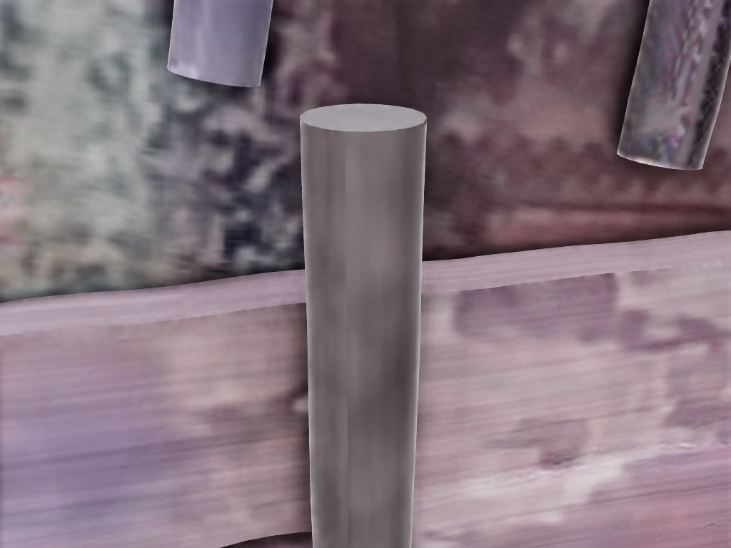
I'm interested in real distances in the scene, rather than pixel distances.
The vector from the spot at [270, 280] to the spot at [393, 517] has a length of 2.3 in.
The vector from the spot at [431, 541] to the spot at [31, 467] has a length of 3.9 in.
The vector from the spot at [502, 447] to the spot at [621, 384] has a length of 1.3 in.
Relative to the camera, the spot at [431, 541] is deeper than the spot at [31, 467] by 1.4 in.
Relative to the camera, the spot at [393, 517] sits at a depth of 6.5 in.
